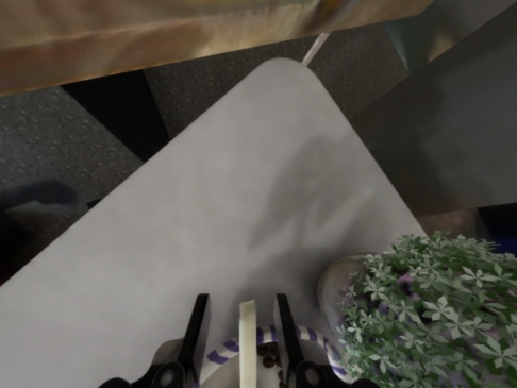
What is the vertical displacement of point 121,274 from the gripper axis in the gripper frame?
up by 0.8 cm
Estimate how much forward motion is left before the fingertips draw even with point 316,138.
10.0 cm
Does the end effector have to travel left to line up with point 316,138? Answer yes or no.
no
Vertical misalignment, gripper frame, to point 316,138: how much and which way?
up by 10.1 cm
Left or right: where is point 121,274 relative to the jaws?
left
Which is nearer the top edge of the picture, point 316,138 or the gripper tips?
point 316,138
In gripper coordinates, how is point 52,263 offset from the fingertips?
left by 12.8 cm, up by 2.3 cm and forward by 1.1 cm
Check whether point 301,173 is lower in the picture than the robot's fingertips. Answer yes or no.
no
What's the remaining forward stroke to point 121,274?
1.6 cm
